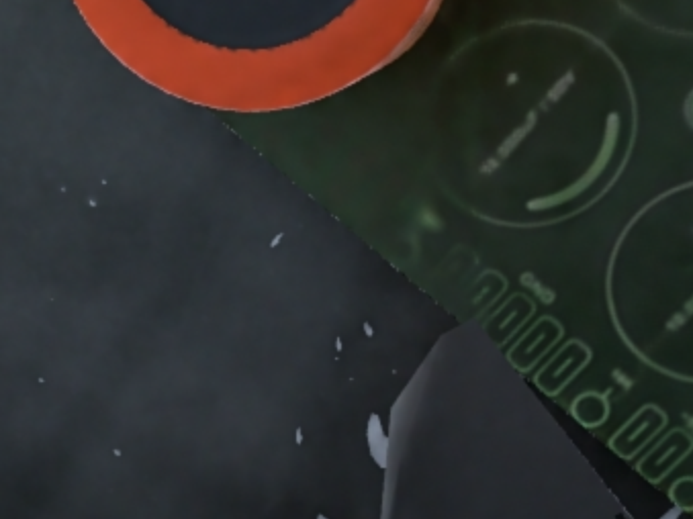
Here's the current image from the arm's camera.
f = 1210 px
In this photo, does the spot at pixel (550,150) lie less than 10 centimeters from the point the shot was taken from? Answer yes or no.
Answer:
no
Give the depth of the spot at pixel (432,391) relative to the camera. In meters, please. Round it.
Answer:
0.07 meters
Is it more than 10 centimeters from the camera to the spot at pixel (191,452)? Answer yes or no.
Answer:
yes
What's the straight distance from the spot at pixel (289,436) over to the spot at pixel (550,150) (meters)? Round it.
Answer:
0.06 meters
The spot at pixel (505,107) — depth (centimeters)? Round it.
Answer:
17 centimeters
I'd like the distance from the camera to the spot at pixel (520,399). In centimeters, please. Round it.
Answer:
7 centimeters
